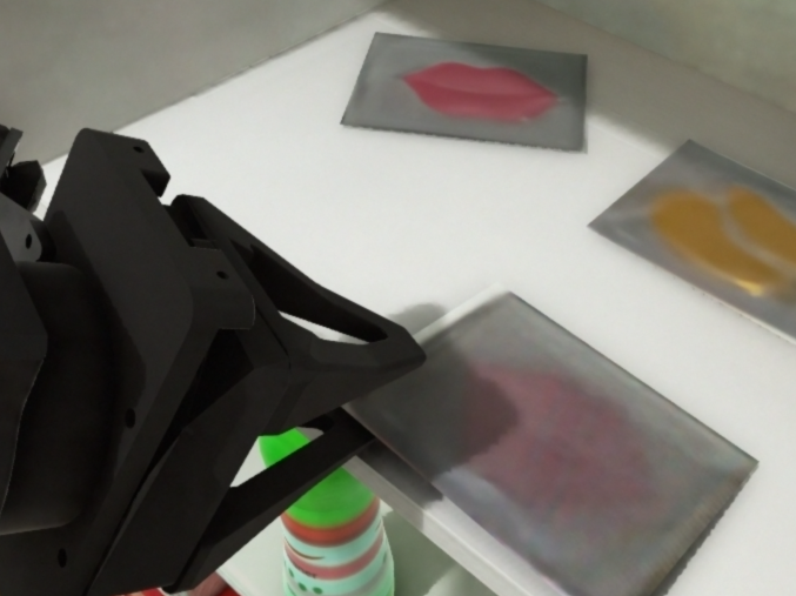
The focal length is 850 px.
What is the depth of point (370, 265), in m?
0.33
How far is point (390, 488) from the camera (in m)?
0.26
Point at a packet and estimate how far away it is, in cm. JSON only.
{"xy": [562, 412], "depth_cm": 26.9}
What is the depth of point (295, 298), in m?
0.23
